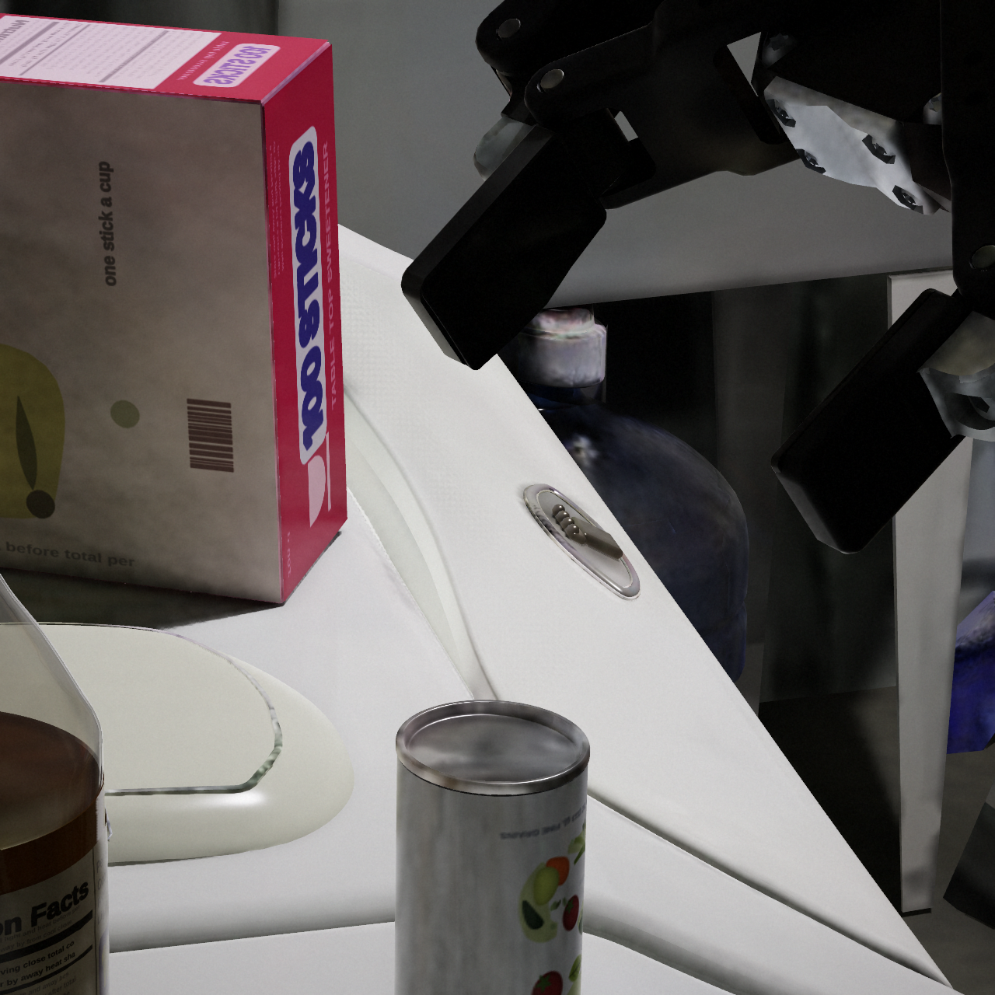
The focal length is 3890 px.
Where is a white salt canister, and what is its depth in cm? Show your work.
Location: (457, 847)
Edges: (395, 846), (585, 848)
Size in pixels = √((585 - 395)² + (848 - 846)²) = 190 px
Real size ≈ 4.0 cm
Distance from the camera = focal length · real size / size in pixels = 3890 · 4.0 / 190 = 81.9 cm
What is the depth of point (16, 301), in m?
1.079
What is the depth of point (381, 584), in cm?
112.1
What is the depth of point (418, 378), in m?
1.396
